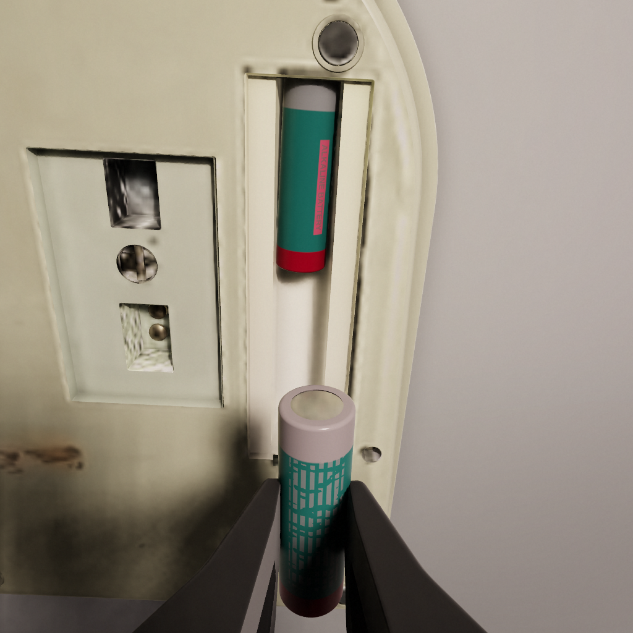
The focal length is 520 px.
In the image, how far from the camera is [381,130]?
0.124m

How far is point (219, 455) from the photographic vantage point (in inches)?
6.50

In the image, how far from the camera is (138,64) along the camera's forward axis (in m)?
0.118

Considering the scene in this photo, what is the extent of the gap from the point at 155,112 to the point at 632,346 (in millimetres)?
175

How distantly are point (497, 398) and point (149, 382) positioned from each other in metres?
0.126

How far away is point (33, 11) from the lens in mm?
114

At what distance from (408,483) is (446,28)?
0.165 meters

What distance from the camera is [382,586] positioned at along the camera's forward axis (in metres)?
0.066

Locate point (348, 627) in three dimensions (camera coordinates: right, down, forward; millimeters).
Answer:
(6, 55, 93)

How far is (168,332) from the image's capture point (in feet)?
0.537

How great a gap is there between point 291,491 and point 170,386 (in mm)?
76

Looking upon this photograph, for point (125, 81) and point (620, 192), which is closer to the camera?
point (125, 81)

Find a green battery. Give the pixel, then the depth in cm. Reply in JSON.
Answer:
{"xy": [322, 434], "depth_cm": 8.9}

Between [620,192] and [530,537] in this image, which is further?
[530,537]

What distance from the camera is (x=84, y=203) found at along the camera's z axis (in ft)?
0.447

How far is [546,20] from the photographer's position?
0.477 ft

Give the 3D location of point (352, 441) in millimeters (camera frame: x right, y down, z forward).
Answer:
(7, 23, 95)
